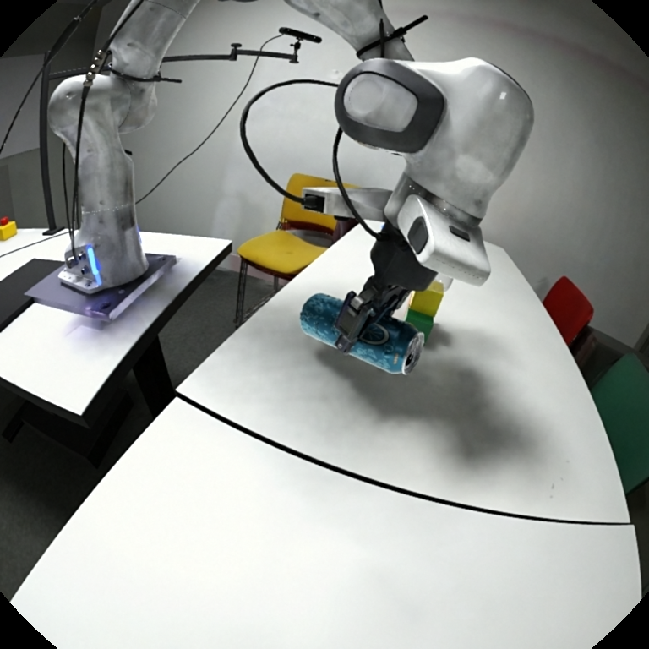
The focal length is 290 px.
[request] I'm wondering how far the blue can located at column 379, row 348 is from the yellow block located at column 428, row 305.
[reply] They're about 20.9cm apart.
[request] Based on this photo, what's the distance between point column 302, row 77 and point column 236, row 215?
[reply] I get 108.4cm.
[request] how far point column 313, row 346 from point column 381, row 171
[reply] 142.8cm
[request] Determine whether point column 138, row 325 is positioned at a distance of less than 24cm from the camera.
[reply] no
[request] Give the 3D distance separating point column 138, row 325 and point column 329, row 445.
[reply] Approximately 35.1cm.
[request] i need the depth for the yellow block located at column 428, row 305
[reply] Maybe 48.5cm.
[request] Range to the blue can located at column 379, row 348?
[reply] Estimated at 32.5cm.
